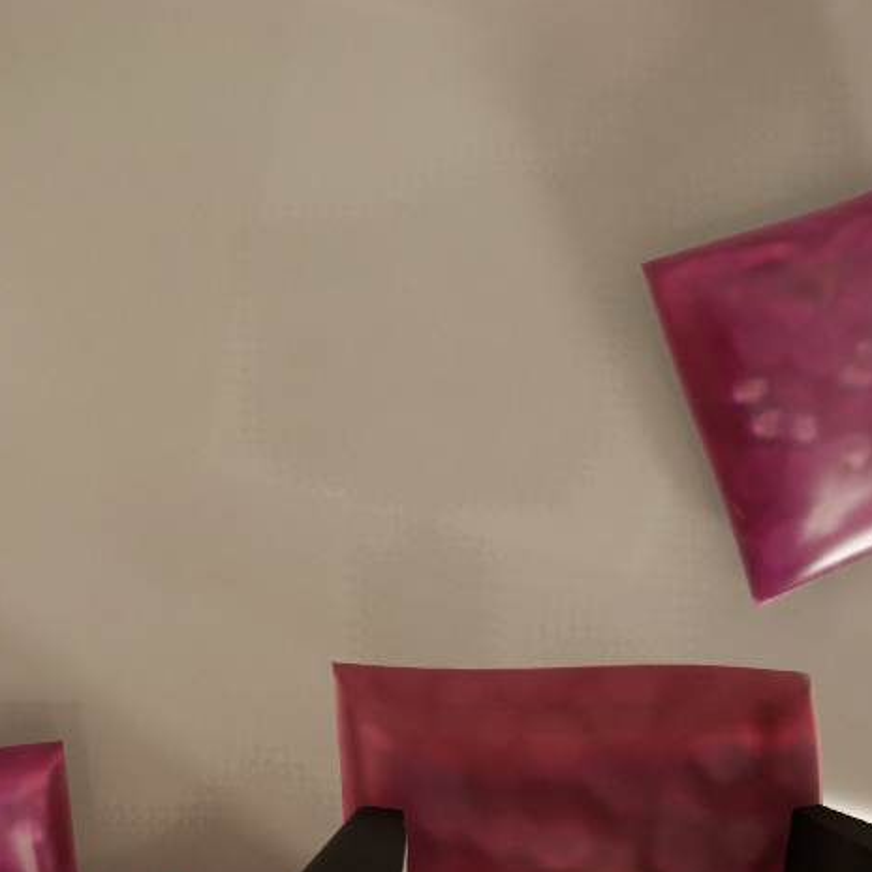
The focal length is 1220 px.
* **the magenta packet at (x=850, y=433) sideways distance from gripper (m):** 0.04 right
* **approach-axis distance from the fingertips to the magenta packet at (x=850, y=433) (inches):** 2
